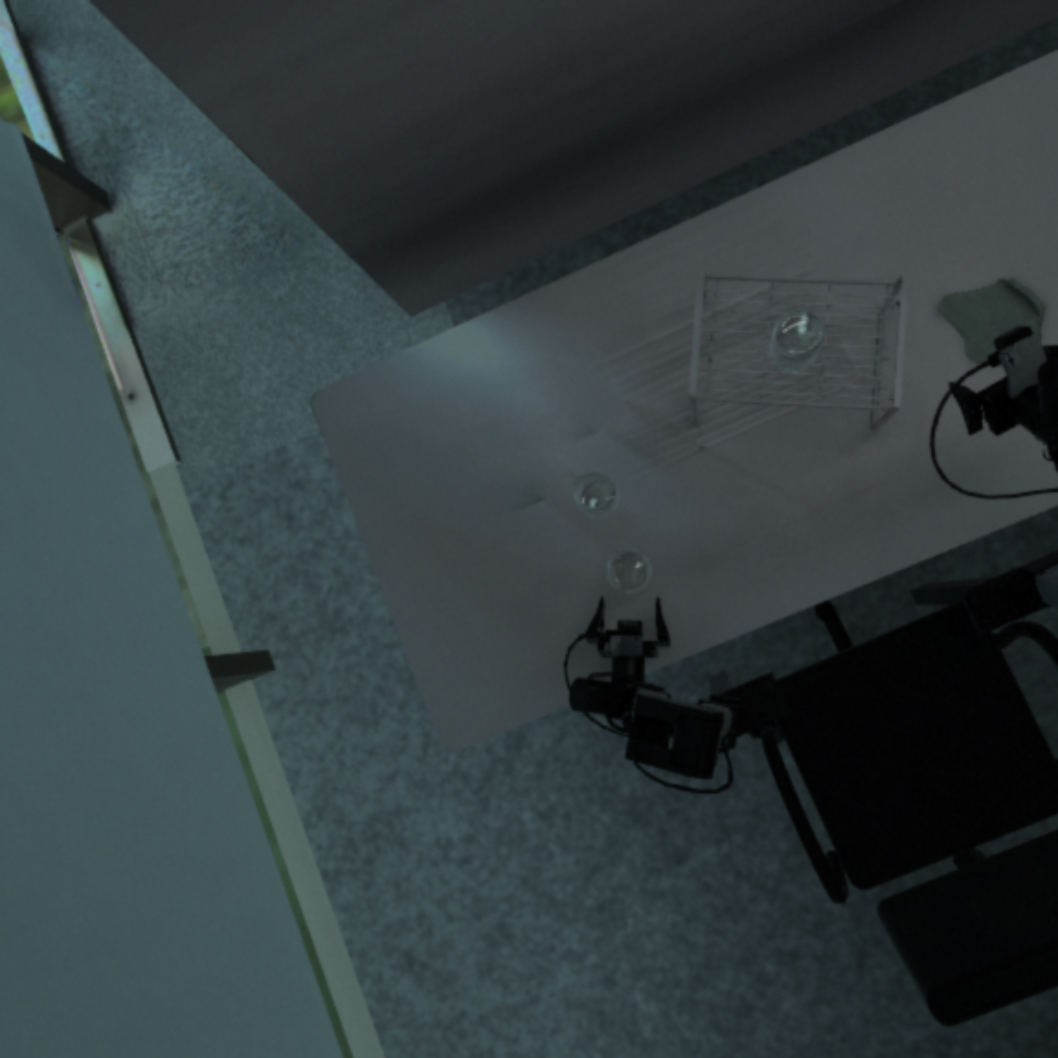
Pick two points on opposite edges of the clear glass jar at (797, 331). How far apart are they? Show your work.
Actual size ≈ 10.3 cm
Edges: (797, 310), (797, 372)
Size in pixels = 372 - 310 = 62 px
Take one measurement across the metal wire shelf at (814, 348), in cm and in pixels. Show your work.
Actual size ≈ 33.8 cm
Edges: (692, 341), (903, 354)
Size in pixels = sqrt((903 - 692)^2 + (354 - 341)^2) = 211 px
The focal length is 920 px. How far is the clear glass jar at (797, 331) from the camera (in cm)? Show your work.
Depth = focal length * actual size / size in pixels = 920 * 10.3 / 62 = 152.8 cm
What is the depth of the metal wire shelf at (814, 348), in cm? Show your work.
Depth = focal length * actual size / size in pixels = 920 * 33.8 / 211 = 147.4 cm
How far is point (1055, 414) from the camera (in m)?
1.122
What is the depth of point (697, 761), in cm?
122.4
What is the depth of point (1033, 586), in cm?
144.3
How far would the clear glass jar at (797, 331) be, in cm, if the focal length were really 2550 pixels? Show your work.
Depth = focal length * actual size / size in pixels = 2550 * 10.3 / 62 = 423.6 cm
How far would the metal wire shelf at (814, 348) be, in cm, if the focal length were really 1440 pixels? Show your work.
Depth = focal length * actual size / size in pixels = 1440 * 33.8 / 211 = 230.7 cm
